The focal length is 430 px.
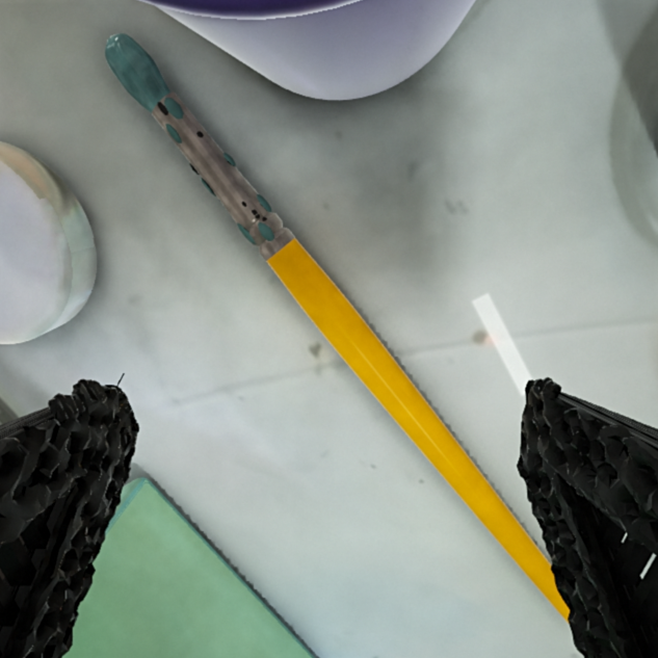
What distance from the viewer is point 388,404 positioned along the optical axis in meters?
0.149

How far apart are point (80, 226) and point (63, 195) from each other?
10 mm

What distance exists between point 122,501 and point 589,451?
0.552 ft

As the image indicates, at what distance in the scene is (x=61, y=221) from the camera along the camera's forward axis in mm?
138

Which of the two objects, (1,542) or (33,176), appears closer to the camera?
(1,542)

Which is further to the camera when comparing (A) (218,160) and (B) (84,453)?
(A) (218,160)

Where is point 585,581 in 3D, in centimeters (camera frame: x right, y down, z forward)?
(4.0, 3.9, 6.7)

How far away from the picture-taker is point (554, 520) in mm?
76

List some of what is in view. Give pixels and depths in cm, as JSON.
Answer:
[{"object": "yellow handled paintbrush", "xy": [257, 219], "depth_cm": 13.2}]

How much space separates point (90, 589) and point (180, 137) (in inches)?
5.82

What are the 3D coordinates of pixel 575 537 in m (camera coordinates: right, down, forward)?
(0.041, 0.035, 0.072)

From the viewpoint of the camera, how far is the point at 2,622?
62 millimetres

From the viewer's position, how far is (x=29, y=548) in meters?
0.069

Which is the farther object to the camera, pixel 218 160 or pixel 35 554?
pixel 218 160

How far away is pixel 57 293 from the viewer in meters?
0.144

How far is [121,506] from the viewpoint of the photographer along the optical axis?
169mm

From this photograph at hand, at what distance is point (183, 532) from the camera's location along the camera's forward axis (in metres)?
0.186
